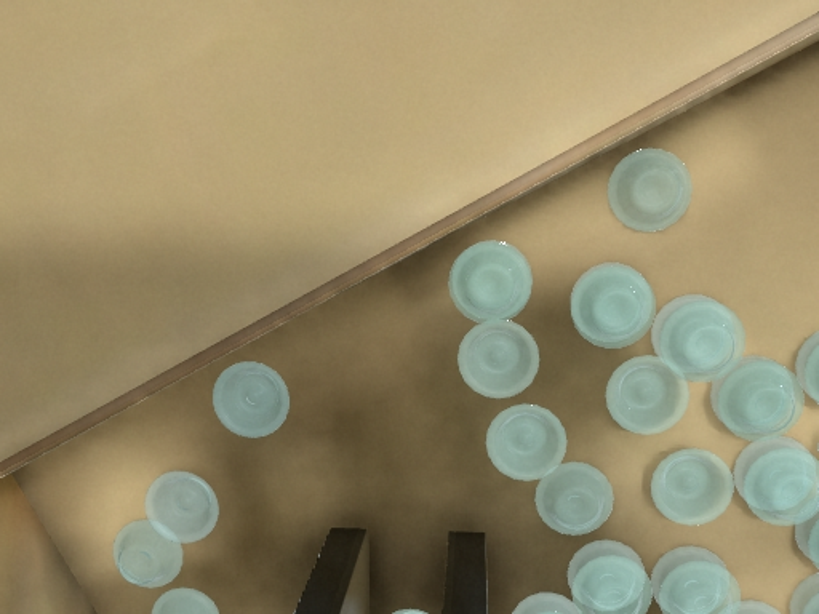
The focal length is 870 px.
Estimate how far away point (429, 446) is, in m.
0.155
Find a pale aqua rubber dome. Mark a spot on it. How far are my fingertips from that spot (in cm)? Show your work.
Where the fingertips would meet: at (408, 581), depth ≈ 15.7 cm
Pale aqua rubber dome: at (242, 392), depth ≈ 15.4 cm
Forward = object depth - fingertip depth = 15.4 - 15.7 = -0.3 cm
Right of the fingertips ≈ -3.0 cm
Down from the fingertips ≈ -3.5 cm
Straight-line distance = √(forward² + right² + down²) = √((-0.3)² + (-3.0)² + (-3.5)²) = 4.6 cm
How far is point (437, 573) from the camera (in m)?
0.159
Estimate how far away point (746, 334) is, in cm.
14.6
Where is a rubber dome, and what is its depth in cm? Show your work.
Pixel: (623, 301)
Opposite edges: (571, 307), (655, 307)
Size in pixels = 655 - 571 = 84 px
True size ≈ 1.3 cm
Distance = focal length · true size / size in pixels = 870 · 1.3 / 84 = 13.5 cm
